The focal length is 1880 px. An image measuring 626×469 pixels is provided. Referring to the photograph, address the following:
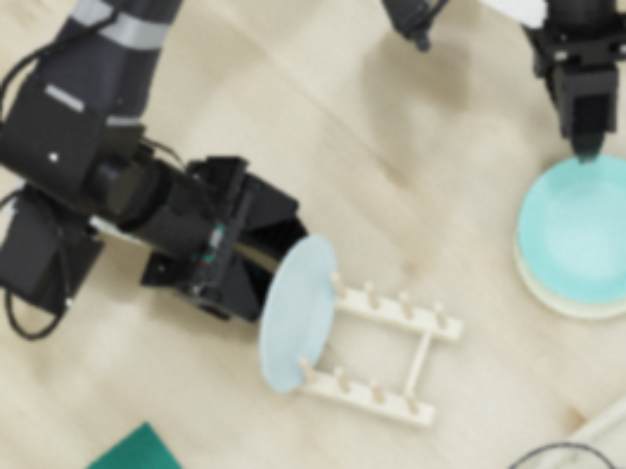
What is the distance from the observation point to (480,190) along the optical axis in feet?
4.699

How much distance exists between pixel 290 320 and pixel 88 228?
165 millimetres

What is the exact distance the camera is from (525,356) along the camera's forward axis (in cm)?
138.7

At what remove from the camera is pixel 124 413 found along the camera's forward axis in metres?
1.412

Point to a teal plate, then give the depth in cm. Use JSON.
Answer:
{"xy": [608, 226], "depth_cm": 139.9}

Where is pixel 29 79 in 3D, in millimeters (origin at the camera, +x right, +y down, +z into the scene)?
(-178, -98, 1197)

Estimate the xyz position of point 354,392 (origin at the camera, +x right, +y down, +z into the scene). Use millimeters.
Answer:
(30, 114, 1377)

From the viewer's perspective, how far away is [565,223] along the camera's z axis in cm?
140.5

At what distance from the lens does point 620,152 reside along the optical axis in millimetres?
1428

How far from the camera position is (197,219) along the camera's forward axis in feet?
4.307

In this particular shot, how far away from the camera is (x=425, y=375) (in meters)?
1.392

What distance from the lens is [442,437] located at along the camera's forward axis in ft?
4.514

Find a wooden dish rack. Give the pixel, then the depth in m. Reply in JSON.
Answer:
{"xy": [361, 396], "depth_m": 1.375}

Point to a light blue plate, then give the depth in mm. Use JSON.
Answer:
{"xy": [288, 332], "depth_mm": 1354}
